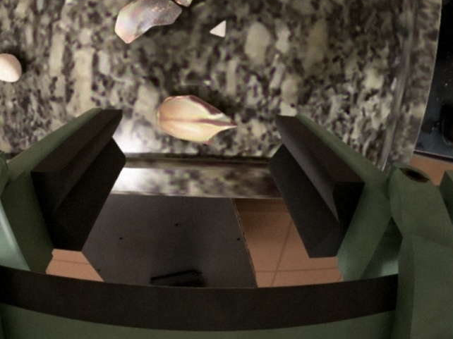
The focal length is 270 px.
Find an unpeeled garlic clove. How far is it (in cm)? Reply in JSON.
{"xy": [197, 122], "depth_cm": 11.8}
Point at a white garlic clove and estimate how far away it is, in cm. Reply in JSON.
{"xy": [7, 72], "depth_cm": 10.5}
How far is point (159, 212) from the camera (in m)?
0.753
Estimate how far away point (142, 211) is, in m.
0.752
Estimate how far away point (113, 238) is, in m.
0.802
